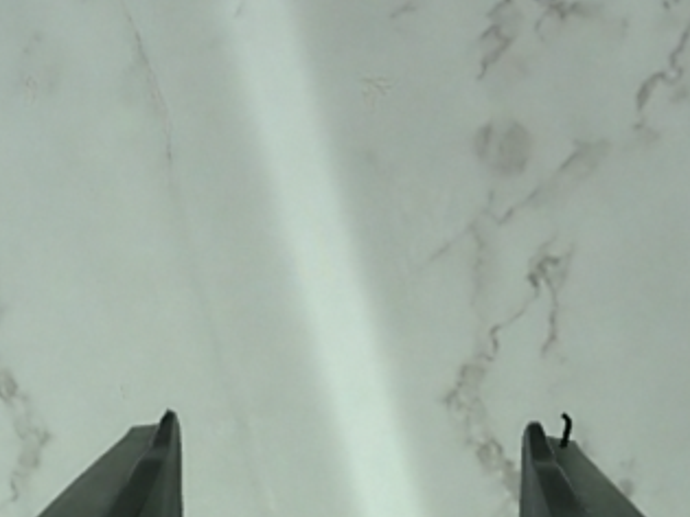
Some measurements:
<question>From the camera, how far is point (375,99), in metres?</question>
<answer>~0.323 metres.</answer>
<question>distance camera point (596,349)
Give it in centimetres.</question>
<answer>~33.0 centimetres.</answer>
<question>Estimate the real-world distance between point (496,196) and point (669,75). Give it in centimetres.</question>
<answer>~4.7 centimetres.</answer>
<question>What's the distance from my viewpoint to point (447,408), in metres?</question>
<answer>~0.343 metres.</answer>
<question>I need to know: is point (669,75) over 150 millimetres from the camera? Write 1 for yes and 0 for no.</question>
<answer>1</answer>
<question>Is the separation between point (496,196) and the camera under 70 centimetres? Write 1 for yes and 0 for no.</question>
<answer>1</answer>
